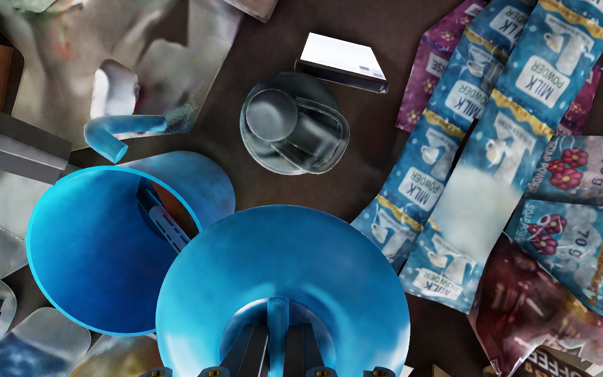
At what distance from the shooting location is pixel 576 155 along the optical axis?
1.267ft

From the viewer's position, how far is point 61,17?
0.41 metres

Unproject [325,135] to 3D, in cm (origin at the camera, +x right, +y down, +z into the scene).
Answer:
(1.6, -3.5, 25.4)

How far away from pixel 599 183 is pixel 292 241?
1.219 feet

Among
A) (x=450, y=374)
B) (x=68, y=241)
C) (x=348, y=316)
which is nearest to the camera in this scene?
(x=348, y=316)

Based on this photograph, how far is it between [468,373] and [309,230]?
441mm

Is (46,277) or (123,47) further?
(123,47)

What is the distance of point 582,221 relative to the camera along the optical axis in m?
0.38

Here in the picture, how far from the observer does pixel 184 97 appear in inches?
16.70

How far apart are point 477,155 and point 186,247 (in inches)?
11.37

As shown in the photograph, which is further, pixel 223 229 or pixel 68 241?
pixel 68 241

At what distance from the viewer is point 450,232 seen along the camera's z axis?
372 mm

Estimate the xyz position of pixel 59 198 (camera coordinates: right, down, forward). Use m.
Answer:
(-0.188, 0.008, 0.293)

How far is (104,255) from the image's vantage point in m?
0.36

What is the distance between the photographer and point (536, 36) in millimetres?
360

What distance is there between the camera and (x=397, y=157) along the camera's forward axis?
1.444 feet

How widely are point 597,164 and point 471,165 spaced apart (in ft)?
0.45
